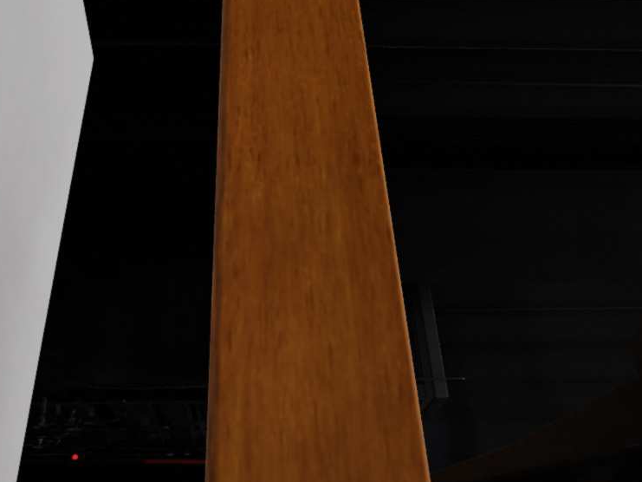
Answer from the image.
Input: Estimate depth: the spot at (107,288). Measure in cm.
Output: 187.7 centimetres.
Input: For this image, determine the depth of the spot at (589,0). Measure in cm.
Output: 177.7 centimetres.
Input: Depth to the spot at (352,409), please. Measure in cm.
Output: 7.7 centimetres.
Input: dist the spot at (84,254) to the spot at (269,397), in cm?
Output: 181.4 centimetres.
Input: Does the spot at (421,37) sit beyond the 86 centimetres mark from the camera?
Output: Yep.
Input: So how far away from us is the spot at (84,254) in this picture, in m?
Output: 1.811 metres.
